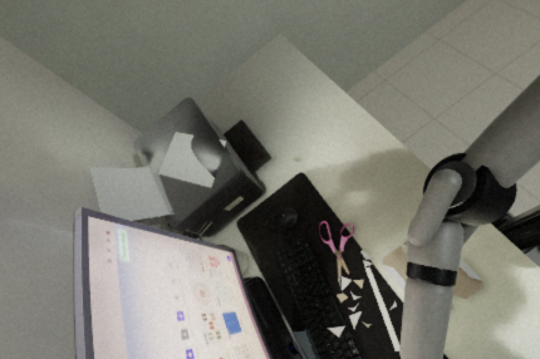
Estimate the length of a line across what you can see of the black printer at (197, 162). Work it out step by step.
Real size ≈ 42.1 cm
Opposite edges: (162, 117), (238, 214)
Size in pixels = sqrt((238 - 162)^2 + (214 - 117)^2) = 123 px
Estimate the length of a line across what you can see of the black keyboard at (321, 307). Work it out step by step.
Real size ≈ 10.3 cm
Opposite edges: (301, 317), (337, 301)
Size in pixels = sqrt((337 - 301)^2 + (317 - 301)^2) = 39 px
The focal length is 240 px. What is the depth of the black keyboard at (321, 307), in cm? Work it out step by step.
Depth = focal length * real size / size in pixels = 240 * 10.3 / 39 = 63.4 cm
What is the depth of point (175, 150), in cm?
75.7
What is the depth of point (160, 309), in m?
0.35
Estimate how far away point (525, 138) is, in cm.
26.0
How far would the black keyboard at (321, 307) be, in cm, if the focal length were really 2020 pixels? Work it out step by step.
Depth = focal length * real size / size in pixels = 2020 * 10.3 / 39 = 533.5 cm
